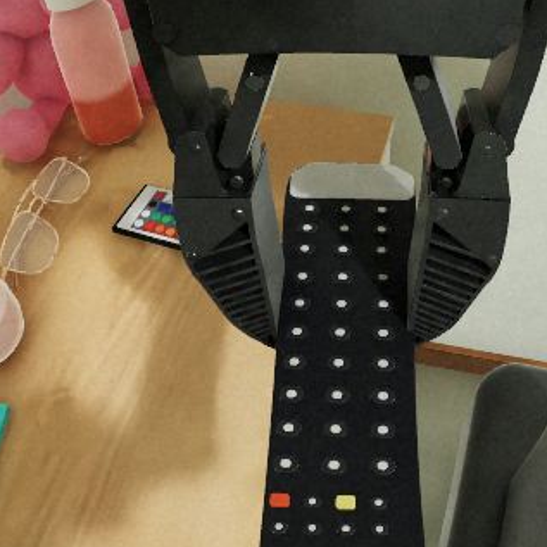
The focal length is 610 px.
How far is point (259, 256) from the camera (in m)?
0.173
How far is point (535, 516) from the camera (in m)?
0.450
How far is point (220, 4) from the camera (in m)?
0.112
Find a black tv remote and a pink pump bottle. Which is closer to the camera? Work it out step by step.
Black tv remote: pixel (333, 534), depth: about 15.5 cm
Pink pump bottle: pixel (106, 113), depth: about 51.6 cm
Depths: 15.5 < 51.6
Closer: black tv remote
